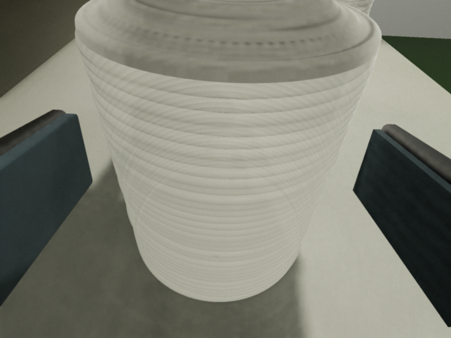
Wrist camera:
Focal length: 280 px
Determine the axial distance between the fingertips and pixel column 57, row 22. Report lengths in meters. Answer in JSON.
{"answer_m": 0.328}
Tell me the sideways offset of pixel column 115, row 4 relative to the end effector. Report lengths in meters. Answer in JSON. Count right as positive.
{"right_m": -0.032}
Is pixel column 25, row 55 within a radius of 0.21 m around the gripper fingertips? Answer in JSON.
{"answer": false}
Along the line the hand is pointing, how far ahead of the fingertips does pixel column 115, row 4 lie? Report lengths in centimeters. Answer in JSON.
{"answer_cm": 2.3}
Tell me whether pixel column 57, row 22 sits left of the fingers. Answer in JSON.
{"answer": true}
